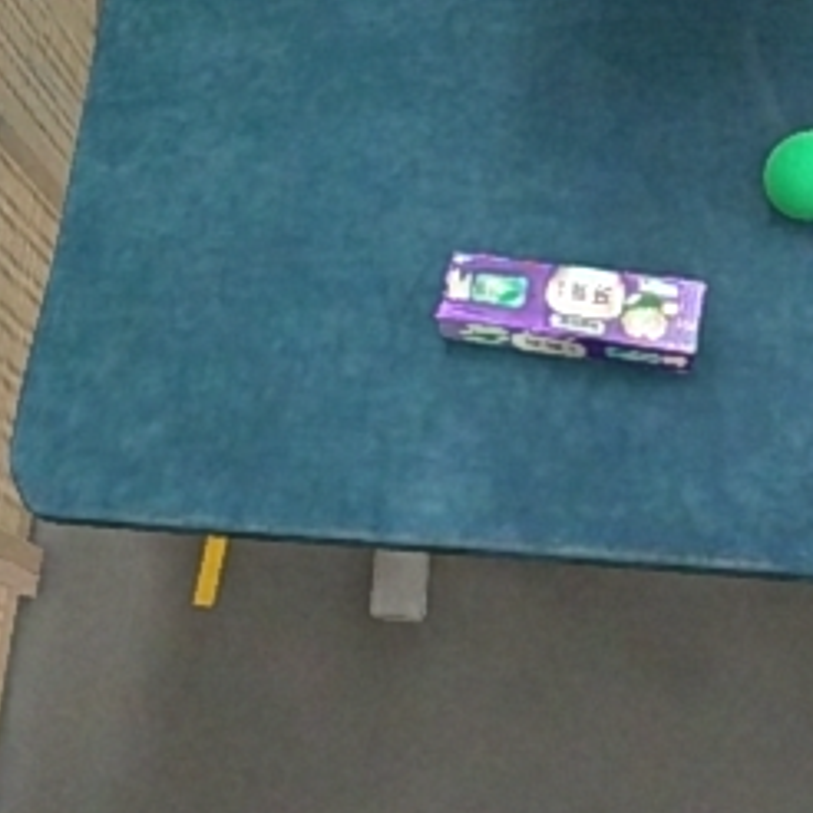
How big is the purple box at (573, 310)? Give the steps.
Actual size: about 18.3 cm
Edge pixels: (443, 292), (696, 328)
Apparent size = sqrt((696 - 443)^2 + (328 - 292)^2) = 256 px
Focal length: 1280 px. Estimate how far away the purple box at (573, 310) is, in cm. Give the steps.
Distance = focal length * actual size / apparent size = 1280 * 18.3 / 256 = 91.5 cm
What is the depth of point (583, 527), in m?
0.918
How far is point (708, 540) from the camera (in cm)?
89.8
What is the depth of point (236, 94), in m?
1.102
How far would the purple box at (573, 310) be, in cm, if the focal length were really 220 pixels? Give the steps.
Distance = focal length * actual size / apparent size = 220 * 18.3 / 256 = 15.7 cm
